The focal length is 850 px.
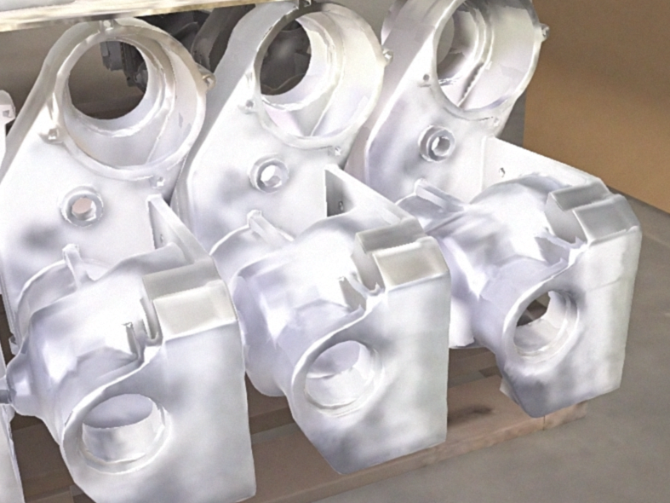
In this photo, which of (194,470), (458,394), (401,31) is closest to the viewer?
(194,470)

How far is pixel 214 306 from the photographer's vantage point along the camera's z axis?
1.881 ft

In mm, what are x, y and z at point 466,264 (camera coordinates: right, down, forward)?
(107, 11, 694)

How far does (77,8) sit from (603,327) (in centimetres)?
48.9

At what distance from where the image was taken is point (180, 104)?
2.445 feet

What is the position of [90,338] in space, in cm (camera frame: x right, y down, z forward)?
(-17.3, 6.1, 59.3)

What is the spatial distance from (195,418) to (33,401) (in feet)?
0.401

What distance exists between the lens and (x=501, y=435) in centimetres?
88.3

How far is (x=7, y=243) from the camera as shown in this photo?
0.682 metres

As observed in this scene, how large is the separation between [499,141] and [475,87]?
0.085 meters

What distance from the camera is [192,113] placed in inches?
28.07

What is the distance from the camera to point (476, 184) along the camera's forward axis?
84.5 cm

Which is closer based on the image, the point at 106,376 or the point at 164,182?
the point at 106,376

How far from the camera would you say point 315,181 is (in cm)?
77.2

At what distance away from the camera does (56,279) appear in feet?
2.246

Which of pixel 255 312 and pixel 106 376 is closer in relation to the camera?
pixel 106 376

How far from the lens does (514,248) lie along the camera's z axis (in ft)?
2.305

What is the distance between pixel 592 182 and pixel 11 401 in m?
0.489

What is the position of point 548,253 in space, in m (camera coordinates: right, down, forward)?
(0.172, 0.002, 0.692)

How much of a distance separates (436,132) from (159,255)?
0.292m

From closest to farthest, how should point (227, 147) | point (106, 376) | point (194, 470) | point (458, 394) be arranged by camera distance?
point (106, 376) < point (194, 470) < point (227, 147) < point (458, 394)

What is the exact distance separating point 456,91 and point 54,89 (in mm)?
410
